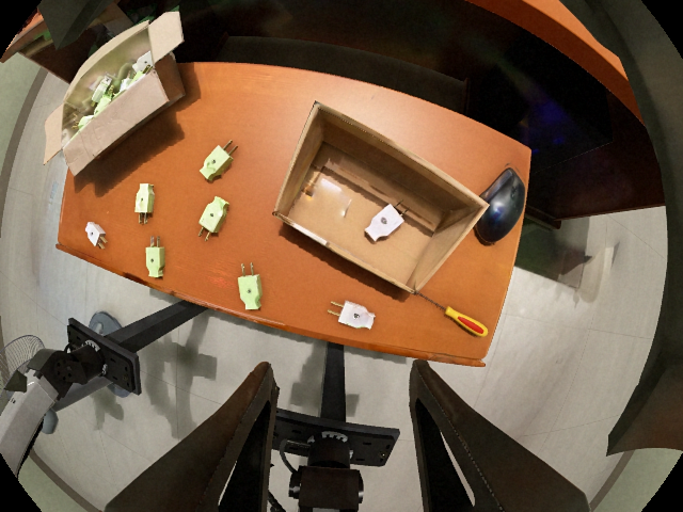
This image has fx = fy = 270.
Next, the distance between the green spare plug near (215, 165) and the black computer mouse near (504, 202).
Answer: 391 mm
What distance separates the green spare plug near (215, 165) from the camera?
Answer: 325 mm
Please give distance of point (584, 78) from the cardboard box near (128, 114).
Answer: 951 mm
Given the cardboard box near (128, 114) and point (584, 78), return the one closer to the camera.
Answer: the cardboard box near (128, 114)
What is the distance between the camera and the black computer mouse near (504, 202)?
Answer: 314 mm
